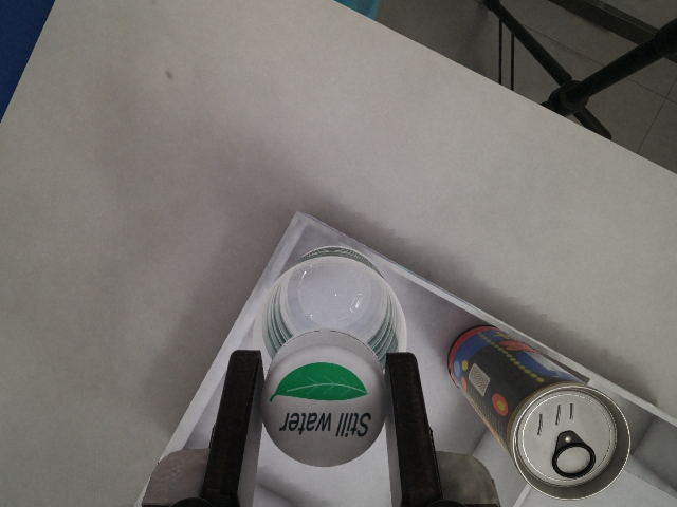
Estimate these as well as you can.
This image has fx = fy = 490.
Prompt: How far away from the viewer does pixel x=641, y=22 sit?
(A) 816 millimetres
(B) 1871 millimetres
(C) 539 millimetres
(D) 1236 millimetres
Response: A

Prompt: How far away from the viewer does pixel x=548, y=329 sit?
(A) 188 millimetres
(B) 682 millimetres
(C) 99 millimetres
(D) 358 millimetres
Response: D

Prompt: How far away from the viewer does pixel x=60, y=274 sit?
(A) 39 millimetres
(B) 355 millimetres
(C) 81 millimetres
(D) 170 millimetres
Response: B

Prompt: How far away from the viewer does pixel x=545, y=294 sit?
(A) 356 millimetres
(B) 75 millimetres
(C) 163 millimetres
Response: A

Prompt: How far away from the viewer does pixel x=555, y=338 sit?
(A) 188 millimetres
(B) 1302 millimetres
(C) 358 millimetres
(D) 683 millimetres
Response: C

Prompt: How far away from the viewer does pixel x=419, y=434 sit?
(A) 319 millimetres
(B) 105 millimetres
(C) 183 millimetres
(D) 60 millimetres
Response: B

